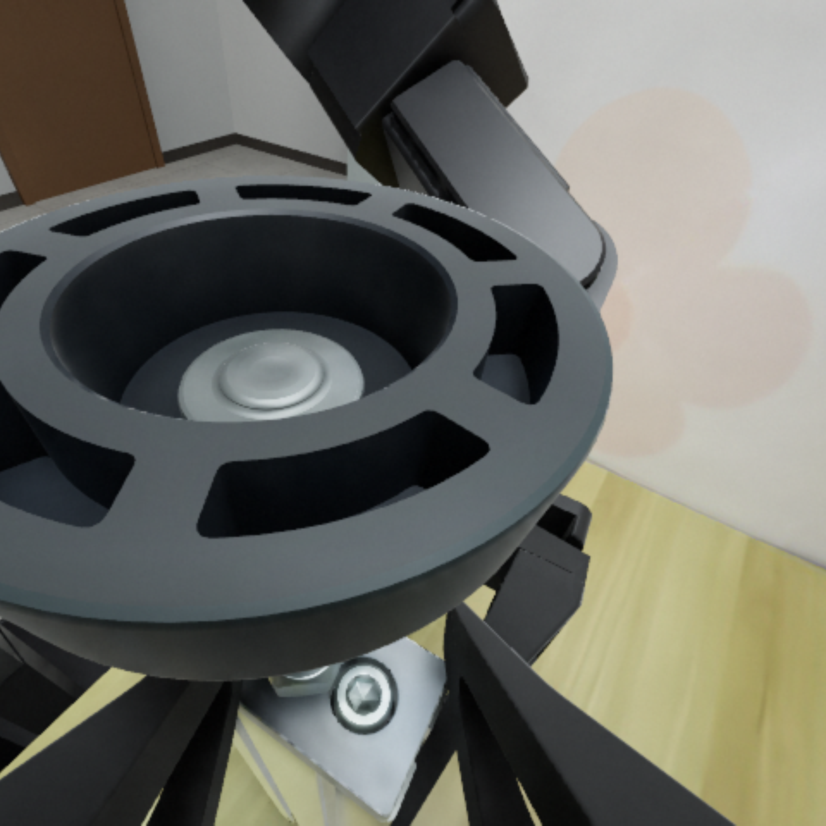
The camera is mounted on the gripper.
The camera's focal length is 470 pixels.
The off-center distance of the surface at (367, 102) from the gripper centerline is 0.4 inches to the right.
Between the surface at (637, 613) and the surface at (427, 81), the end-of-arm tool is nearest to the surface at (427, 81).
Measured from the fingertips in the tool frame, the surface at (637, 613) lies 10.2 inches to the right, 9.6 inches down and 9.8 inches forward.
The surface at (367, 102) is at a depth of 10.5 inches.
